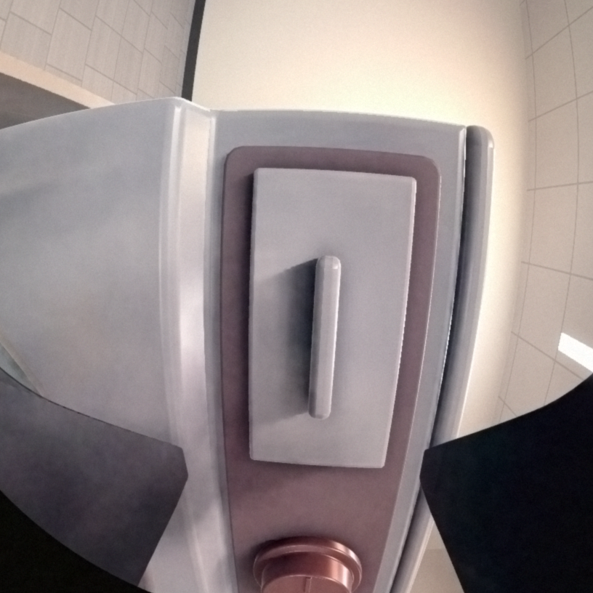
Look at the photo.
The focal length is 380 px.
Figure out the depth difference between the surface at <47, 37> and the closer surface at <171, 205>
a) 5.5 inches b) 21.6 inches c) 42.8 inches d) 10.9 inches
c
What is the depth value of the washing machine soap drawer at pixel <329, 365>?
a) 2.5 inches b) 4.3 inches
b
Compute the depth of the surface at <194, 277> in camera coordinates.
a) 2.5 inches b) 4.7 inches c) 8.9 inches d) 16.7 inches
b
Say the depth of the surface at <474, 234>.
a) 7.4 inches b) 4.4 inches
b
